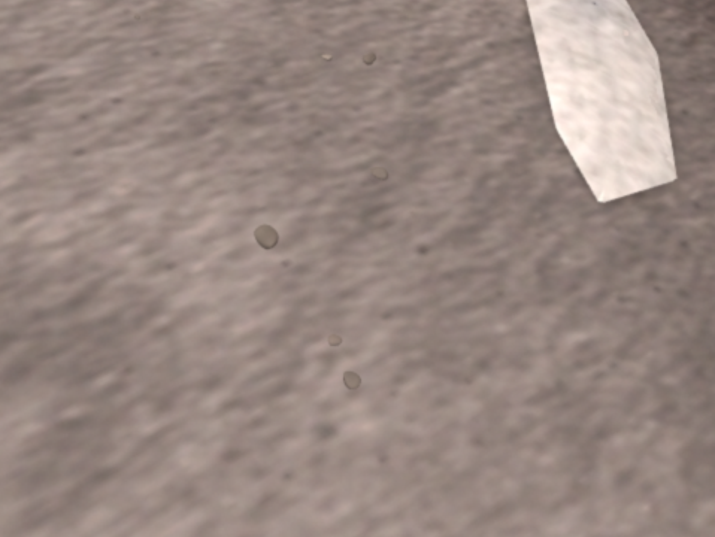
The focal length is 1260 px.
Which is nearer to us in this shot, the surface at (250, 345) or the surface at (266, 14)?
=> surface at (250, 345)
How far does the surface at (160, 407) sit from the surface at (47, 361) (inches)? Just the number.
=> 3.0
Depth to the surface at (121, 308), please. In inches, please. Just the number.
=> 32.2
The surface at (47, 361) — depth (inches)? Just the number.
=> 30.9
Guess how far the surface at (160, 407) is from the lens. In inches, please. Just the number.
=> 30.4
How far is the surface at (250, 345) from the surface at (121, 308) (inches)? Just the number.
=> 3.4
What's the length of the vector from the surface at (227, 491) to the surface at (266, 14) (inches)? Just the number.
=> 17.6
